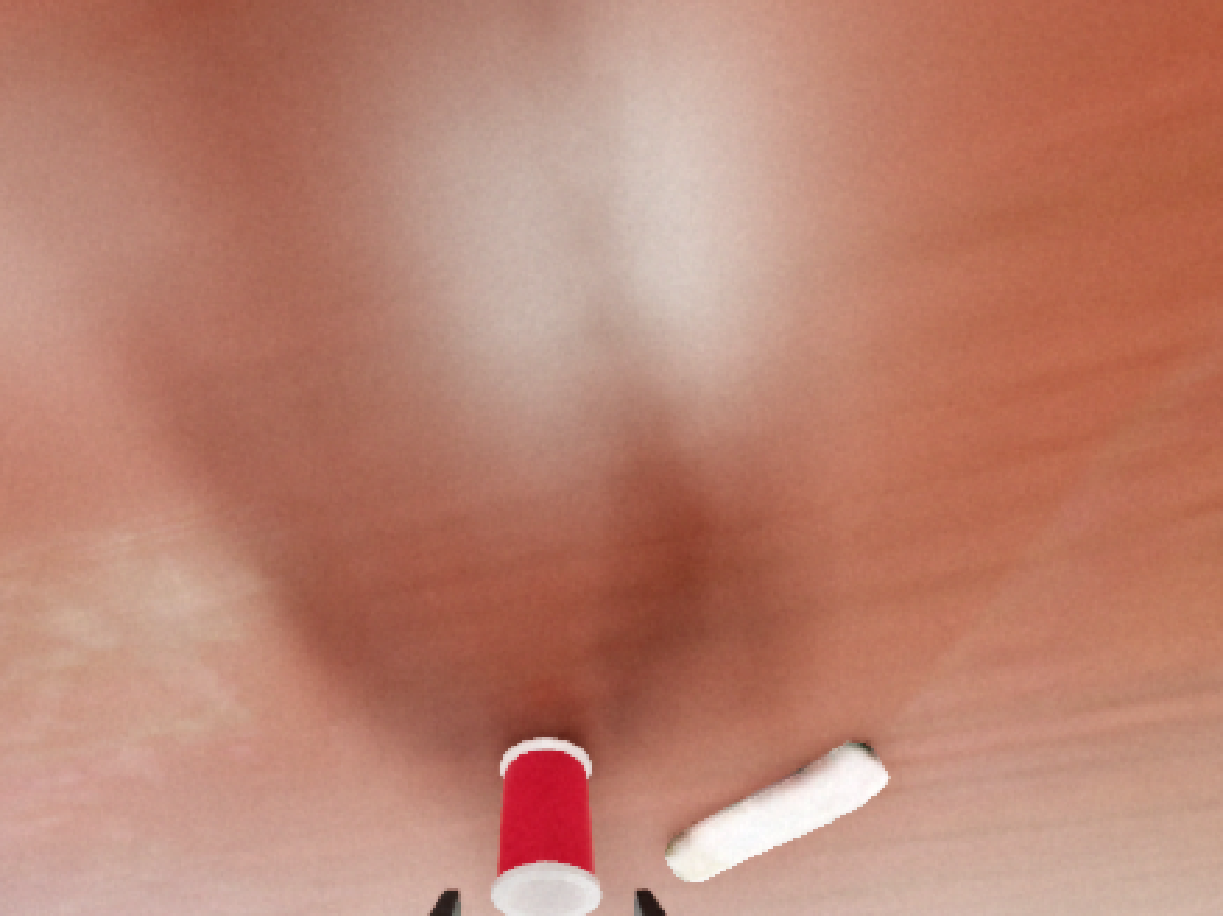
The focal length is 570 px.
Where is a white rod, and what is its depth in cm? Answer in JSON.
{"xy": [777, 819], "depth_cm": 14.3}
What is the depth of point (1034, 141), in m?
0.07
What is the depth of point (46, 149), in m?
0.07
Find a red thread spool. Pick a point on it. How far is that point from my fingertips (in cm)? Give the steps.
Where the fingertips would meet: at (547, 913), depth: about 11.4 cm
Red thread spool: at (537, 883), depth: about 12.5 cm
Forward = object depth - fingertip depth = 12.5 - 11.4 = 1.1 cm
Right of the fingertips: about -0.2 cm
Down from the fingertips: about 0.3 cm
Straight-line distance = sqrt(forward^2 + right^2 + down^2) = sqrt(1.1^2 + (-0.2)^2 + 0.3^2) = 1.2 cm
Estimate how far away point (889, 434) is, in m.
0.10
